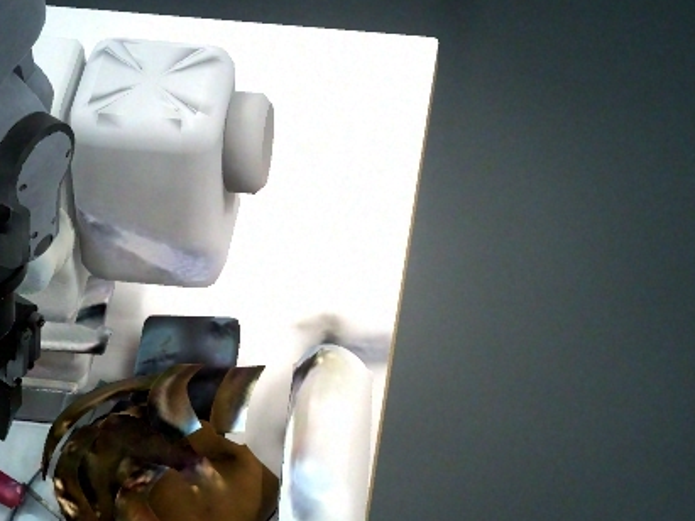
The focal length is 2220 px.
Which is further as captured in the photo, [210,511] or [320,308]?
[320,308]

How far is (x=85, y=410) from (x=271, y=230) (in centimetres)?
27.6

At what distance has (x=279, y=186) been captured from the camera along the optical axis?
1744 millimetres

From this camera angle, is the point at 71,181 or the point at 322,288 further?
the point at 322,288

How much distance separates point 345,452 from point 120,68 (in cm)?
29.3

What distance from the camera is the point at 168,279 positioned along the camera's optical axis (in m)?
1.513

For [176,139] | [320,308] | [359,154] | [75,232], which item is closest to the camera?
[176,139]

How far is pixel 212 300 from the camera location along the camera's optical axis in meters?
1.654

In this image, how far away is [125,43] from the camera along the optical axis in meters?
1.484

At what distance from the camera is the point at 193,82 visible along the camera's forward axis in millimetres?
1455

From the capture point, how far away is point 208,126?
1.430m

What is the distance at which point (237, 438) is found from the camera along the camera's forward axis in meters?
1.556

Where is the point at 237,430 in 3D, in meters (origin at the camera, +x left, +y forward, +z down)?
(0.074, 1.488, 0.114)

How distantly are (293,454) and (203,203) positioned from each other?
0.576 feet

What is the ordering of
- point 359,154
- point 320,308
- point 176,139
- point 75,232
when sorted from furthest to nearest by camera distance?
point 359,154 > point 320,308 > point 75,232 > point 176,139

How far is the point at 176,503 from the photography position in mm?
1455

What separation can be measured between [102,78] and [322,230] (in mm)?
303

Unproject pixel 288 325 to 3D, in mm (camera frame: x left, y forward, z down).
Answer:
(44, 1635, 48)

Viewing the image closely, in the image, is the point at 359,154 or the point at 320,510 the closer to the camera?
the point at 320,510

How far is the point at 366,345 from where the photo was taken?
162.1 cm

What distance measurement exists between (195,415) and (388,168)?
0.357 m

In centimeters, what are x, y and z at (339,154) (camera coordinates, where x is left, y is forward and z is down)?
(0.7, 177.1, -8.4)

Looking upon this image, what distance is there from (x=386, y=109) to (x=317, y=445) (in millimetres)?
434
